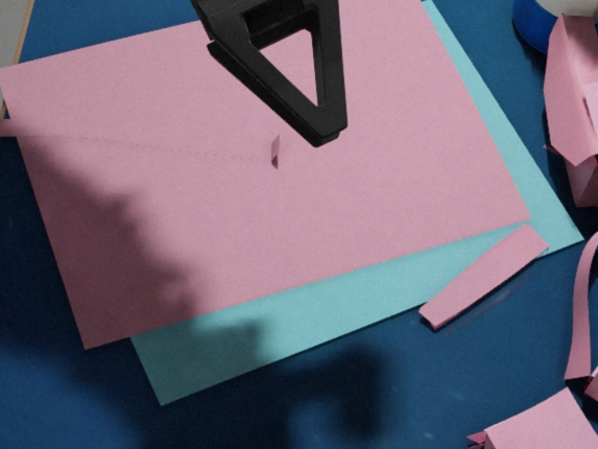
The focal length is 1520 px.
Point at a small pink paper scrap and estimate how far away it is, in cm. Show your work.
Location: (528, 247)
Edge pixels: (472, 263), (491, 289)
Size in the image = sqrt((491 - 472)^2 + (289 - 263)^2) = 32 px
Physical size: about 2.0 cm
Distance from the camera = focal length * physical size / size in the image = 1520 * 2.0 / 32 = 95.0 cm
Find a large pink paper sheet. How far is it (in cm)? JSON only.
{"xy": [293, 229], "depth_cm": 96.8}
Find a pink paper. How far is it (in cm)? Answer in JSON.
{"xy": [23, 126], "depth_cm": 99.2}
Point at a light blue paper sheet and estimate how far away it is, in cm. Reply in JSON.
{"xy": [381, 296], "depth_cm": 94.9}
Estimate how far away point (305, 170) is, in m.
0.993
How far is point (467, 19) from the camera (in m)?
1.081
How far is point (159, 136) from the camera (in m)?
0.997
